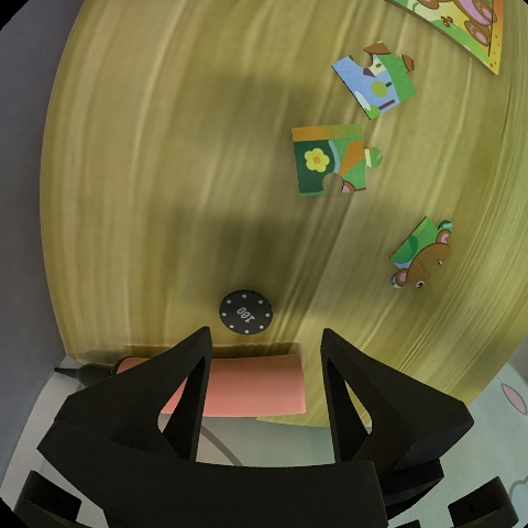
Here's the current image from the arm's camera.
Getting the TCP in line with the pink cylinder @ <256, 383> takes 0.008m to the left and 0.062m down.
Pointing the fingers straight at the spot at pixel <106, 57> calls for a shift of 0.110m to the left and 0.166m up.
To be level with the small black round disc, the gripper must still advance 0.055m.
The forward distance from the fingertips along the approach axis to the pink cylinder @ <256, 383> is 0.022m.
Lining my fingers up with the small black round disc takes a sideways move of 0.020m to the left.
